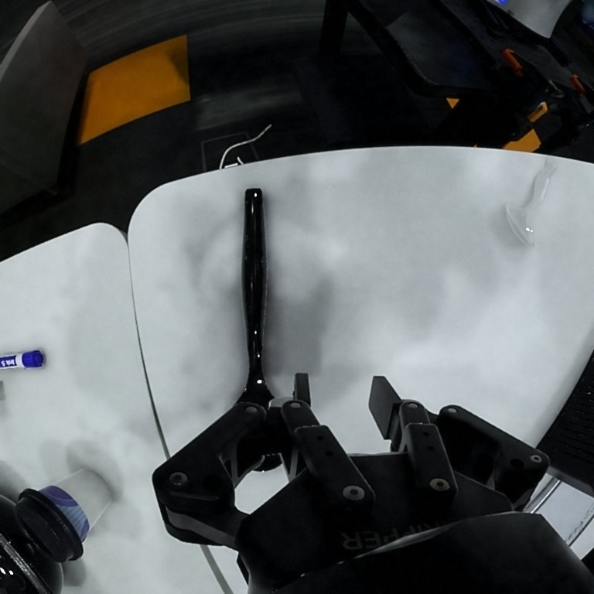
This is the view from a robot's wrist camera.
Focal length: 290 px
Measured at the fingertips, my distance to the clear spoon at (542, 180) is 38.5 cm.
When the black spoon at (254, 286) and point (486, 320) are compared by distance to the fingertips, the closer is the black spoon at (254, 286).
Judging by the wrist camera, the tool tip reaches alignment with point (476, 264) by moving up.
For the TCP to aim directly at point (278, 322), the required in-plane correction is 3.9 cm to the left and 2.0 cm up.
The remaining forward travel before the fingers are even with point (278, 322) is 8.8 cm.
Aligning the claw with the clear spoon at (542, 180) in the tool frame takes 30.8 cm to the right and 19.3 cm up.
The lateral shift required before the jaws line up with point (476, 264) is 16.5 cm to the right.
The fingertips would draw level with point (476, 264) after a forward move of 10.6 cm.
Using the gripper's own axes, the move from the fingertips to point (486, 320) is 17.4 cm to the right, 1.6 cm up and 9.3 cm forward.
